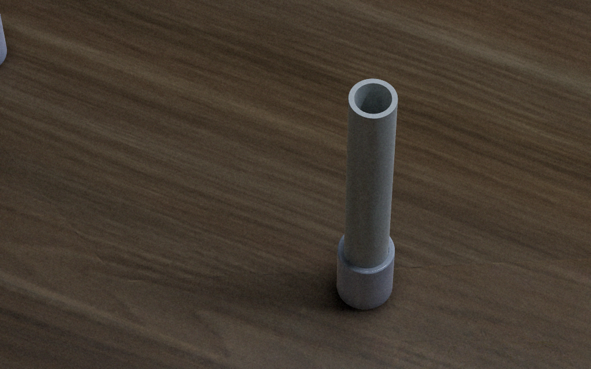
distance from camera to point (11, 104)	1.3 m
range to point (515, 286)	1.3 m
camera-to-point (12, 168) distance	1.3 m
measured distance point (12, 168) to point (456, 166)	0.3 m
